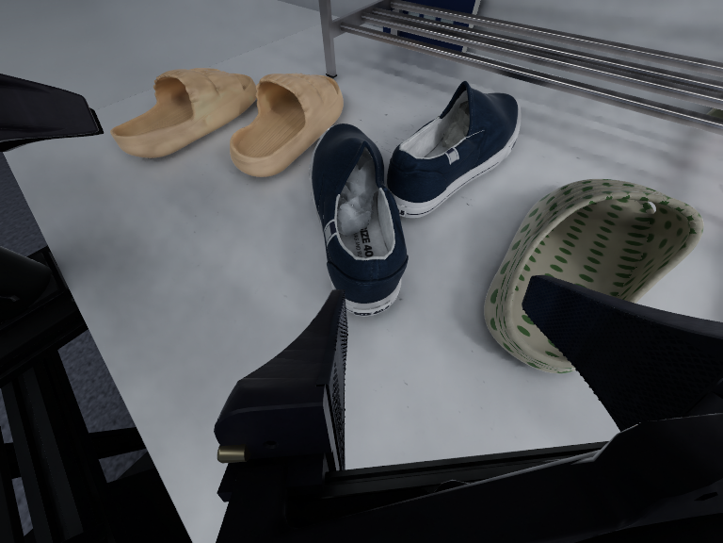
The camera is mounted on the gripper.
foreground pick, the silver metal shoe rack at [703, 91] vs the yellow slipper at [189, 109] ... silver metal shoe rack
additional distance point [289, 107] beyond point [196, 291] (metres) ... 0.141
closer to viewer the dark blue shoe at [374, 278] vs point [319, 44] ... dark blue shoe at [374, 278]
